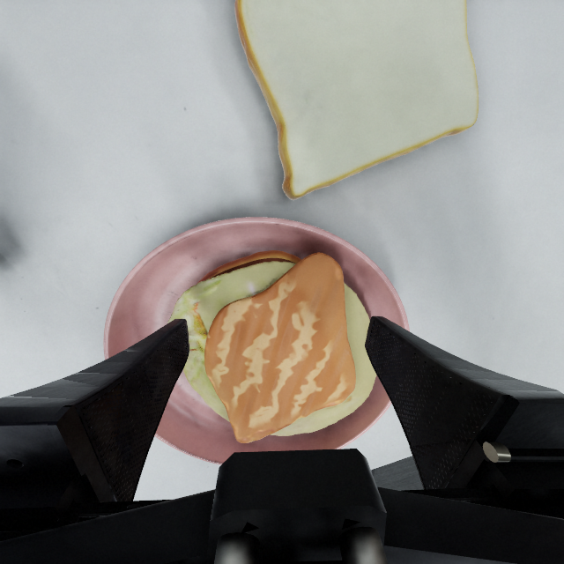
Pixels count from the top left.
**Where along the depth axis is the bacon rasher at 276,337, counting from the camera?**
155 mm

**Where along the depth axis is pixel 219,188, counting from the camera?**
149 mm

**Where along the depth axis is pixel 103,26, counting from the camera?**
120 mm

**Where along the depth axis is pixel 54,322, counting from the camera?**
179 mm

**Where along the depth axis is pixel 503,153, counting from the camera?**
148 mm

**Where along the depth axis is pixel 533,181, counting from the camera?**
155 mm

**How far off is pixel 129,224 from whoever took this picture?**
155 mm

